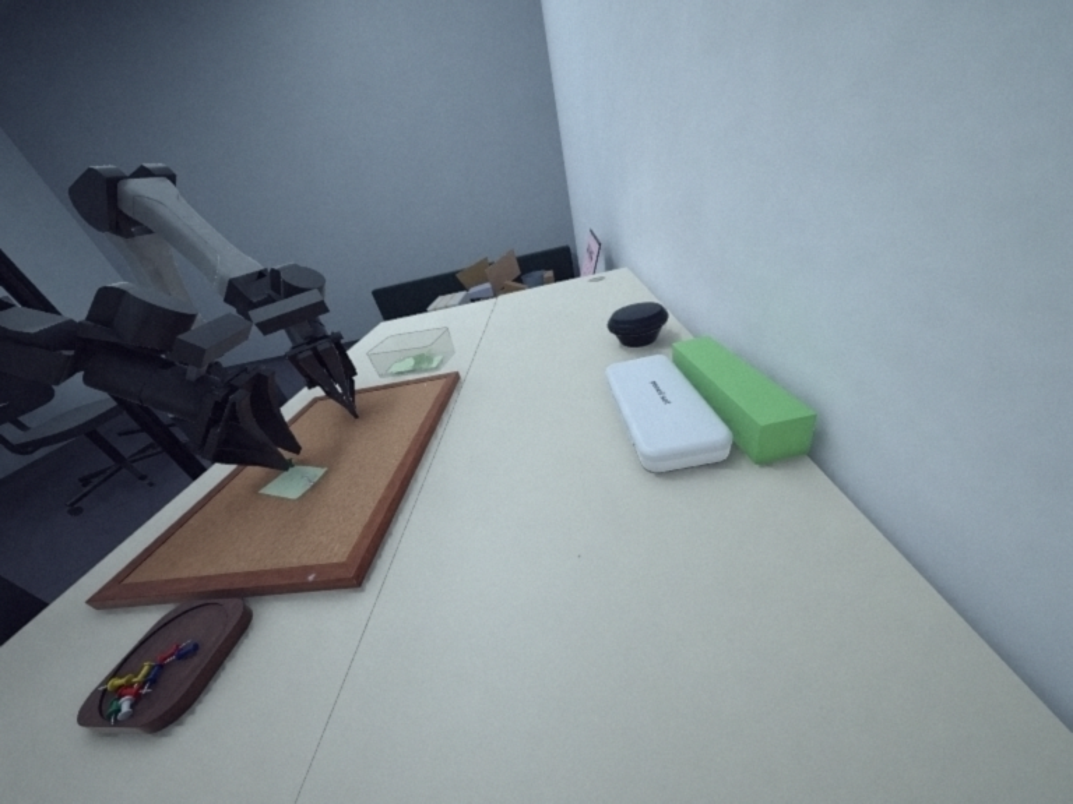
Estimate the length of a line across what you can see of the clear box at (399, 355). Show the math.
Real span ≈ 16.6 cm
Opposite edges: (370, 360), (453, 347)
Span in pixels = √((453 − 370)² + (360 − 347)²) = 84 px
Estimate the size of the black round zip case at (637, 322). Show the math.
Real span ≈ 8.9 cm
Opposite edges: (619, 341), (657, 303)
Span in pixels = √((657 − 619)² + (341 − 303)²) = 54 px
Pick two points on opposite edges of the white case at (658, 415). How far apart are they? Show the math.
Real span ≈ 9.1 cm
Opposite edges: (627, 429), (702, 398)
Span in pixels = √((702 − 627)² + (429 − 398)²) = 81 px
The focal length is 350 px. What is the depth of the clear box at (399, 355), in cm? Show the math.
Depth = focal length × real span ÷ span in pixels = 350 × 16.6 ÷ 84 = 69.2 cm
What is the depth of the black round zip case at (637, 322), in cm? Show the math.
Depth = focal length × real span ÷ span in pixels = 350 × 8.9 ÷ 54 = 57.7 cm
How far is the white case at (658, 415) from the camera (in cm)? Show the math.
Depth = focal length × real span ÷ span in pixels = 350 × 9.1 ÷ 81 = 39.3 cm
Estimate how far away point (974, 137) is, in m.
0.173
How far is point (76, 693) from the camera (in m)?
0.289
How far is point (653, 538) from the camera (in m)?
0.294
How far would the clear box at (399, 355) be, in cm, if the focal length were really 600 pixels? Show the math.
Depth = focal length × real span ÷ span in pixels = 600 × 16.6 ÷ 84 = 118.6 cm
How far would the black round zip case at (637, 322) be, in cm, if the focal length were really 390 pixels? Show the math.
Depth = focal length × real span ÷ span in pixels = 390 × 8.9 ÷ 54 = 64.3 cm
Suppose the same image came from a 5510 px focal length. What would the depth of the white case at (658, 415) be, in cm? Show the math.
Depth = focal length × real span ÷ span in pixels = 5510 × 9.1 ÷ 81 = 619.0 cm
